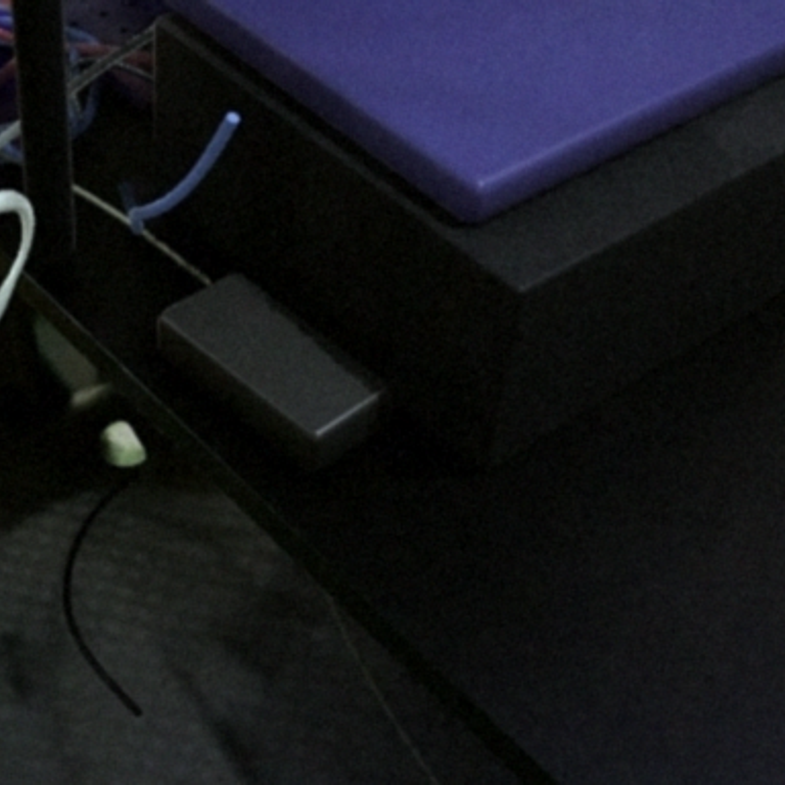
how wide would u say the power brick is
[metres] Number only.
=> 0.066
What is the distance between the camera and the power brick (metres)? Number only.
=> 0.865
